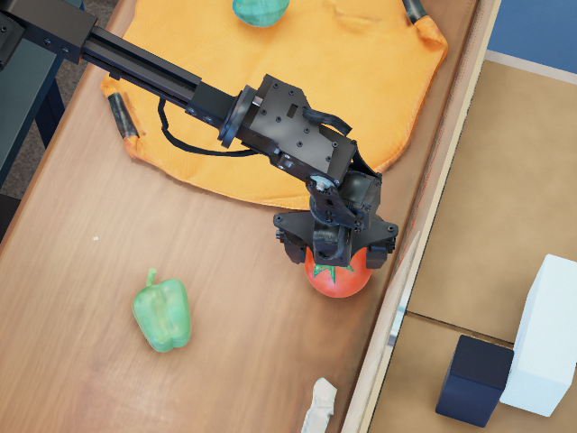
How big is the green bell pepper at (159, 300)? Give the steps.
Actual size ≈ 7.2 cm
Opposite edges: (151, 268), (171, 349)
Size in pixels = √((171 − 151)² + (349 − 268)²) = 83 px
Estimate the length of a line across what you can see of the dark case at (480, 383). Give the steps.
Actual size ≈ 4.2 cm
Opposite edges: (446, 373), (503, 390)
Size in pixels = √((503 − 446)² + (390 − 373)²) = 59 px
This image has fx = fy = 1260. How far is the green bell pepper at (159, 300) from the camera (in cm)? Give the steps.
Depth = focal length × actual size ÷ size in pixels = 1260 × 7.2 ÷ 83 = 109.3 cm
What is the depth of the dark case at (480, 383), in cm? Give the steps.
Depth = focal length × actual size ÷ size in pixels = 1260 × 4.2 ÷ 59 = 89.7 cm
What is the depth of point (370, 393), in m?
0.921
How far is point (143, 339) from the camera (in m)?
1.095
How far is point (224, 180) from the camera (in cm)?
115.6
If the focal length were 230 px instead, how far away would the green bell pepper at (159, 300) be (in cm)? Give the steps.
Depth = focal length × actual size ÷ size in pixels = 230 × 7.2 ÷ 83 = 20.0 cm
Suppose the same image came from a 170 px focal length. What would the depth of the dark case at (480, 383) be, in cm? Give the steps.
Depth = focal length × actual size ÷ size in pixels = 170 × 4.2 ÷ 59 = 12.1 cm
